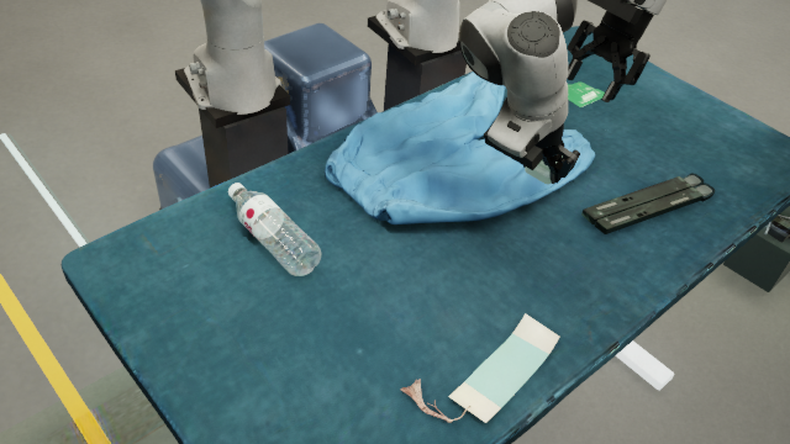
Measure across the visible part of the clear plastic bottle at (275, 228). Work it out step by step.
Physical span ≈ 6.1 cm
Opposite edges: (261, 243), (288, 217)
Span in pixels = √((288 - 261)² + (243 - 217)²) = 37 px
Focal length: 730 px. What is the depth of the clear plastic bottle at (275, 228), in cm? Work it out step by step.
Depth = focal length × physical span / span in pixels = 730 × 6.1 / 37 = 120.4 cm
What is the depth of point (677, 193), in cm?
140.8
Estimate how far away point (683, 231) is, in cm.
135.4
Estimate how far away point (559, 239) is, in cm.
131.4
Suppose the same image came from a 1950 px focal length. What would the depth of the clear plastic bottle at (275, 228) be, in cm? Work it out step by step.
Depth = focal length × physical span / span in pixels = 1950 × 6.1 / 37 = 321.5 cm
